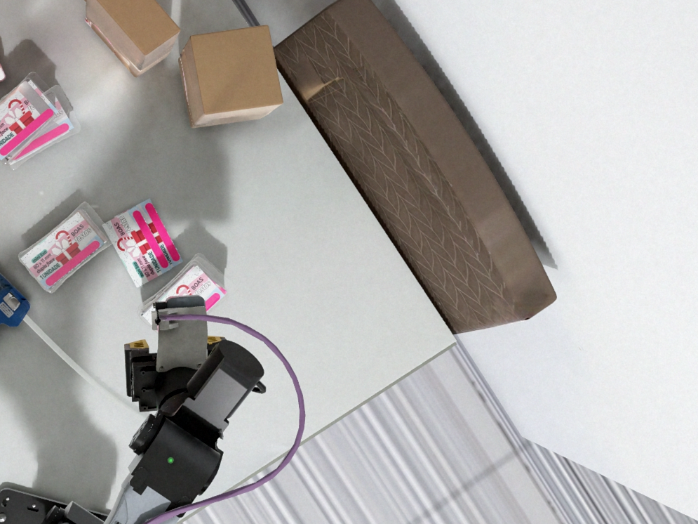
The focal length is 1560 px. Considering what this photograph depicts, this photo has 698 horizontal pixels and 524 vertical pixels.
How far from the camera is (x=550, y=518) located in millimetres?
2864

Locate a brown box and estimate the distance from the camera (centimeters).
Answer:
(125, 31), 170.2 centimeters

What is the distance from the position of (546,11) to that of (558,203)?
1.221 feet

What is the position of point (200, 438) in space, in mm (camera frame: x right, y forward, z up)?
(-150, 1576, -178)

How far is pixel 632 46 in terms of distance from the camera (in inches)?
50.22

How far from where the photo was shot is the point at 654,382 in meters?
1.821

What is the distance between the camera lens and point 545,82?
1530mm

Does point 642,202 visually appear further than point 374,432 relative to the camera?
No

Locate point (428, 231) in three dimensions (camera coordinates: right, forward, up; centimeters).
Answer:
(9.9, 192.8, 3.8)

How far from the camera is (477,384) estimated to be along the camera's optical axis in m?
2.836

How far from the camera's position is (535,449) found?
285.7 centimetres

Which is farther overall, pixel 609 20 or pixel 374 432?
pixel 374 432

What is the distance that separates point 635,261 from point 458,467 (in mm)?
1282

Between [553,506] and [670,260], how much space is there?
1.429 metres

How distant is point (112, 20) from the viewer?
1.712 metres

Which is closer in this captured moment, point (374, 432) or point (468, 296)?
point (468, 296)

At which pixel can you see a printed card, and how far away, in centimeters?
(132, 237), 194.7 centimeters

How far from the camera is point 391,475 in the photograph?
281.3cm

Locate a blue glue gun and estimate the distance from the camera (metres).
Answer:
(13, 309), 1.910 metres

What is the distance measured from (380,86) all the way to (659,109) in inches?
22.09

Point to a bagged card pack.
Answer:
[78,227]
